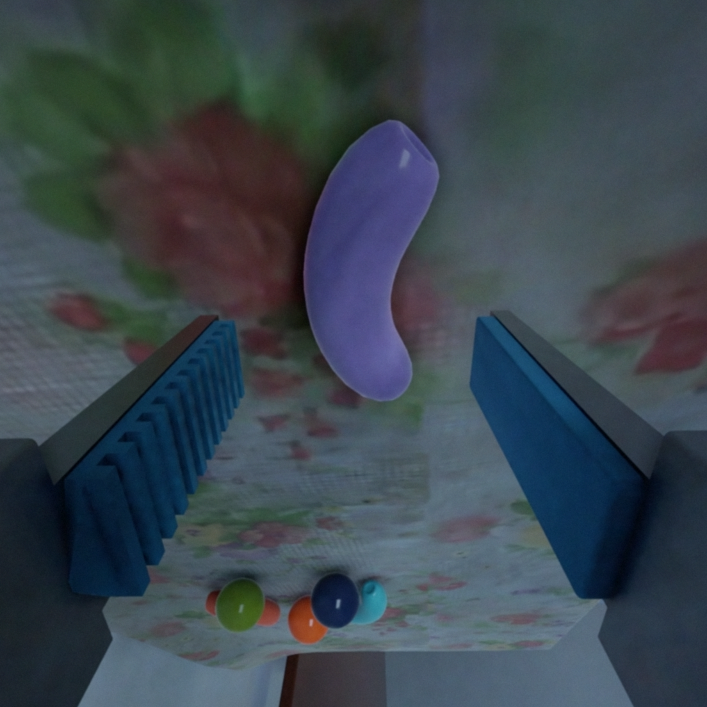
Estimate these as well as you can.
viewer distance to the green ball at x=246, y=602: 27.8 cm
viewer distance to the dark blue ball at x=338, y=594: 26.8 cm
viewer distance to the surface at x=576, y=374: 5.7 cm
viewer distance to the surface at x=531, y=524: 22.6 cm
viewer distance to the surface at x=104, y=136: 8.1 cm
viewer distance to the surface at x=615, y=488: 3.8 cm
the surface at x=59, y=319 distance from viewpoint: 11.5 cm
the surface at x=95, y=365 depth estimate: 12.9 cm
